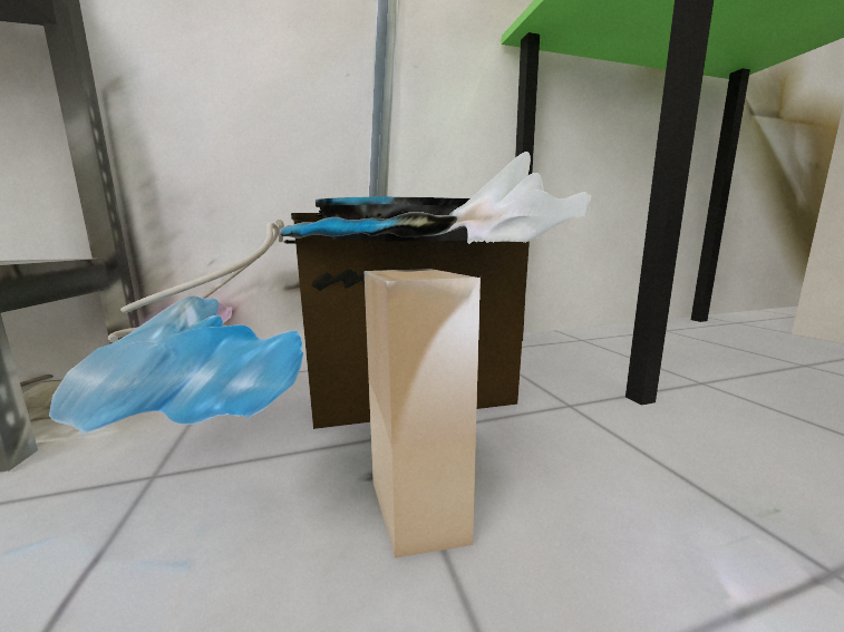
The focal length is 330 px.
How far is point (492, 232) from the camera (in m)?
0.280
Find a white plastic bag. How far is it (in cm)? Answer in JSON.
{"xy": [505, 211], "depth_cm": 27.6}
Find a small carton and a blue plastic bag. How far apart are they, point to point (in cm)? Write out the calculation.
Small carton: pixel (428, 428), depth: about 26.8 cm
Blue plastic bag: pixel (177, 343), depth: about 33.6 cm
Offset across the image: about 25.6 cm
Depth offset = 33.6 - 26.8 = 6.8 cm
Distance = sqrt(offset across the image^2 + depth offset^2) = sqrt(25.6^2 + 6.8^2) = 26.5 cm
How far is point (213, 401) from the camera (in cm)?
31.0
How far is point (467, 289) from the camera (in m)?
0.250
